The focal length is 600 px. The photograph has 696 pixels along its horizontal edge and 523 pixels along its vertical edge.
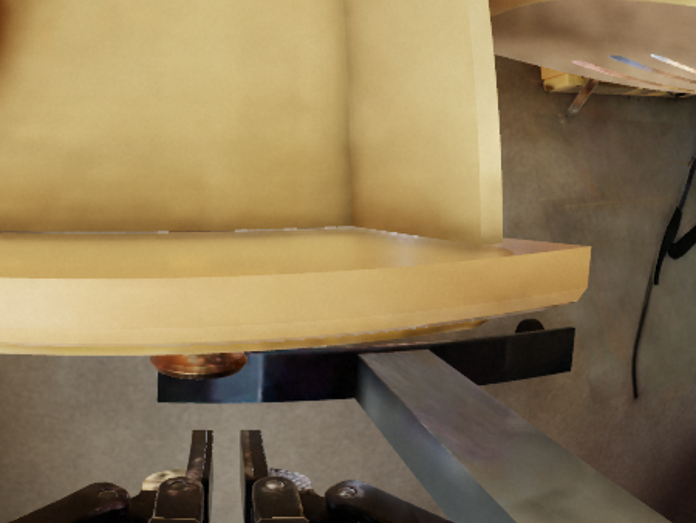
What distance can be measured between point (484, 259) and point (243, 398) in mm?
622

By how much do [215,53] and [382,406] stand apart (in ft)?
1.659

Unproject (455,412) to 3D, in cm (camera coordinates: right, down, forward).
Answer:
(11.1, 15.4, 59.4)

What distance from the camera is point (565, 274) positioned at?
0.477ft

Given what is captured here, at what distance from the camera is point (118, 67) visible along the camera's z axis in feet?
0.720

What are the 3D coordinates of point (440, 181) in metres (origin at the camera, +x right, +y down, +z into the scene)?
(0.028, -0.023, 0.178)

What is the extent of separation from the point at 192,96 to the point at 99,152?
0.045 m

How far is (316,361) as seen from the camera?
29.15 inches

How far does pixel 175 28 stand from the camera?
0.225 meters

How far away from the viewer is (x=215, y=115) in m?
0.235

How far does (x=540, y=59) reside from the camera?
38.8 cm

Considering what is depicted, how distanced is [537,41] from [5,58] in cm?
30.0

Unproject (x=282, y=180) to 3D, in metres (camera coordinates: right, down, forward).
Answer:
(-0.027, -0.034, 0.246)

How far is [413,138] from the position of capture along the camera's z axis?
0.633 feet

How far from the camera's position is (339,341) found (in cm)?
14.8

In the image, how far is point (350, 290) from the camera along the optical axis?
0.127 meters

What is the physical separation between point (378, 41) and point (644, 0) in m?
0.108
